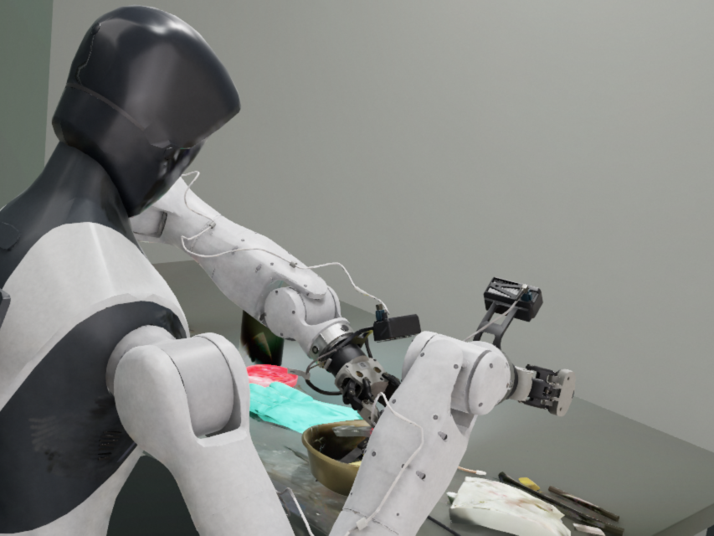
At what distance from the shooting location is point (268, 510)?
115.5 centimetres

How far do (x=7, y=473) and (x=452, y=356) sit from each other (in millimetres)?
545

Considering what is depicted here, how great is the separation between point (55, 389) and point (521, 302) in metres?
0.565

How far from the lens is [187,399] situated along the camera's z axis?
117.7 cm

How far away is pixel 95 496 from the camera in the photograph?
1.365 metres

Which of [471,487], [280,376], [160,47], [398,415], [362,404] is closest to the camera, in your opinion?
[398,415]

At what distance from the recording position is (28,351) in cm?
123.4

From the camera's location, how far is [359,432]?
63.89 inches

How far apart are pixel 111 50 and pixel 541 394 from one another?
26.04 inches

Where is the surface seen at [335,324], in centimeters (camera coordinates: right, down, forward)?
(-3.3, 8.5, 165.0)

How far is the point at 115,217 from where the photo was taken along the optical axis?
1.332 metres

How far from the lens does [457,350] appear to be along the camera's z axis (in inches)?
47.46

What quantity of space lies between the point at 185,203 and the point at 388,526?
2.356 ft

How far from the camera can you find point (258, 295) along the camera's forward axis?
1.693 meters

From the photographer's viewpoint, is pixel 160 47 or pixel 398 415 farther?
pixel 160 47

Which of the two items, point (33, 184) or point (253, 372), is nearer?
point (33, 184)

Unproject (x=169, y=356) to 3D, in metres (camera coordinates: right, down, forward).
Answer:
(-0.202, 0.095, 1.191)
